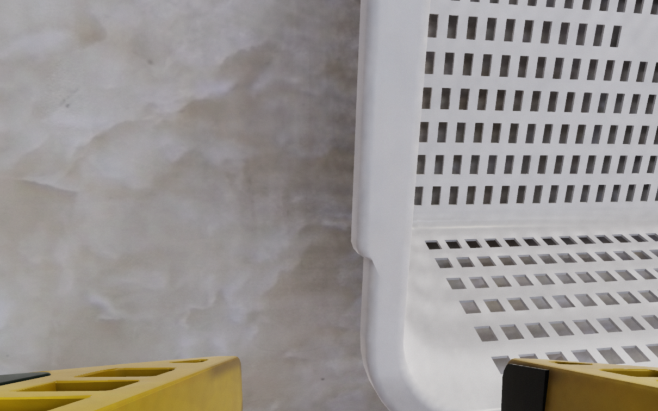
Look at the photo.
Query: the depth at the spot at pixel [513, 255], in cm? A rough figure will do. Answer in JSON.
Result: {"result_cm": 20}
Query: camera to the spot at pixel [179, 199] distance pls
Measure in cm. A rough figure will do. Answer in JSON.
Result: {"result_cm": 20}
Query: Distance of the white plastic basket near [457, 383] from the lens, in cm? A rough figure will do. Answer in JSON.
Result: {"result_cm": 14}
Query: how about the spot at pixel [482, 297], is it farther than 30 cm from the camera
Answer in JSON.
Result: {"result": false}
